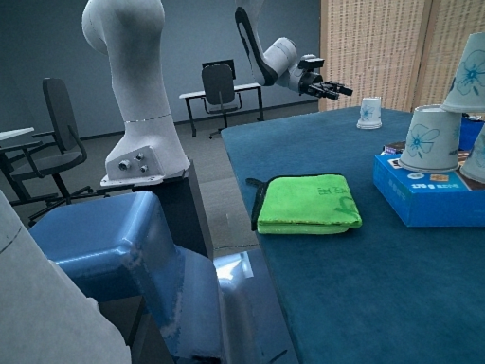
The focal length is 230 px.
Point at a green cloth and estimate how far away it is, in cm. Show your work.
Pixel: (323, 214)
Edges: (252, 207), (355, 202)
Size in pixels = √((355 − 252)² + (207 − 202)²) = 103 px
Actual size ≈ 14.7 cm
Distance from the camera = focal length × actual size ÷ size in pixels = 230 × 14.7 ÷ 103 = 32.8 cm
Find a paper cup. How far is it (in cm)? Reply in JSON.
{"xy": [428, 122], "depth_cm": 29.9}
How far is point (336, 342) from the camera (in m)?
0.188
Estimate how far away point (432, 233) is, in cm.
28.4
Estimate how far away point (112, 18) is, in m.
0.393
